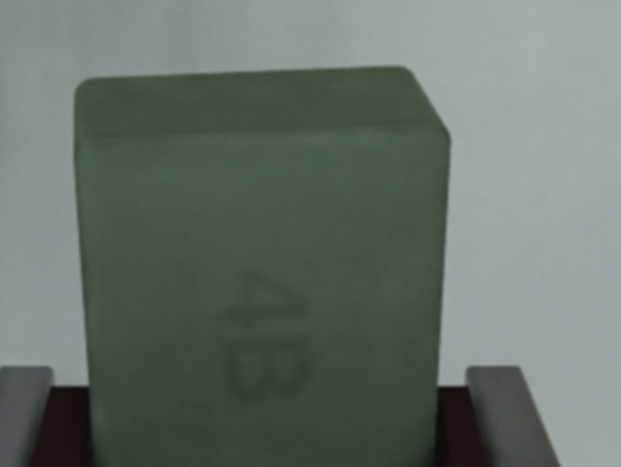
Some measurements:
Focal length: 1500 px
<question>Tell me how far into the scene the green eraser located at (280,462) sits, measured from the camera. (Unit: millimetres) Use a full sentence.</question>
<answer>Seen from the camera, the green eraser located at (280,462) lies at a depth of 89 millimetres.</answer>
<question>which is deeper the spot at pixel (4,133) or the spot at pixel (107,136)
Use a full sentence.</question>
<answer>Between the spot at pixel (4,133) and the spot at pixel (107,136), the object deeper in the scene is the spot at pixel (4,133).</answer>
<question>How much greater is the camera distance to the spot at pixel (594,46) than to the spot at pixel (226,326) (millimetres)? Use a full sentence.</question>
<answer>The offset in depth of the spot at pixel (594,46) relative to the spot at pixel (226,326) is 124 millimetres.</answer>
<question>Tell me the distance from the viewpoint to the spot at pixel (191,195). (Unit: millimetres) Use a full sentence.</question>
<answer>Looking through the camera, the spot at pixel (191,195) is about 81 millimetres away.</answer>
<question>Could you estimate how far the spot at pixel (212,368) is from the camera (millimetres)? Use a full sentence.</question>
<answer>Along the camera's viewing axis, the spot at pixel (212,368) is 86 millimetres out.</answer>
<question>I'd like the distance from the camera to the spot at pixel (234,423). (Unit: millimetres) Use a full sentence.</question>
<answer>The spot at pixel (234,423) sits 88 millimetres from the camera.</answer>
